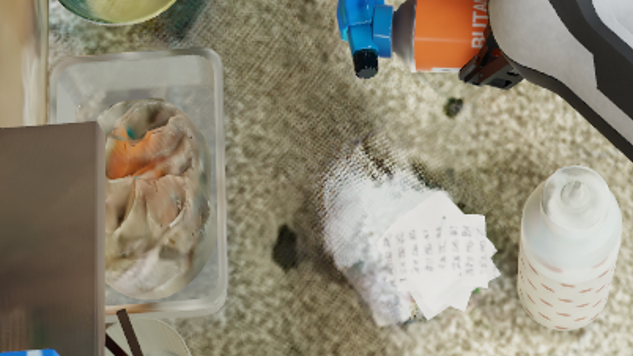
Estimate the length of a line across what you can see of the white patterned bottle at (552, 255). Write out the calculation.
Real span ≈ 7.5 cm
Endpoints: (519, 249), (615, 266)
Apparent span = √((615 - 519)² + (266 - 249)²) = 97 px
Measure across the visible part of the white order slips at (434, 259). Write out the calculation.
Real span ≈ 8.8 cm
Endpoints: (403, 291), (478, 216)
Apparent span = √((478 - 403)² + (291 - 216)²) = 106 px
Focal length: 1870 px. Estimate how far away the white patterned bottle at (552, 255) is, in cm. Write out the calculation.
Distance = focal length · real span / apparent span = 1870 · 7.5 / 97 = 144.6 cm
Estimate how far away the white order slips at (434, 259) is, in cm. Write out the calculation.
Distance = focal length · real span / apparent span = 1870 · 8.8 / 106 = 155.2 cm
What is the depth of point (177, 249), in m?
1.58
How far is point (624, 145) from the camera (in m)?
1.17
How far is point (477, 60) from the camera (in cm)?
148.7
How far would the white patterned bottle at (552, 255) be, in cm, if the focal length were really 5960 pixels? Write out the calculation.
Distance = focal length · real span / apparent span = 5960 · 7.5 / 97 = 460.8 cm
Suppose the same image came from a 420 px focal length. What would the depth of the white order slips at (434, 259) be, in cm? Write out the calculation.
Distance = focal length · real span / apparent span = 420 · 8.8 / 106 = 34.9 cm
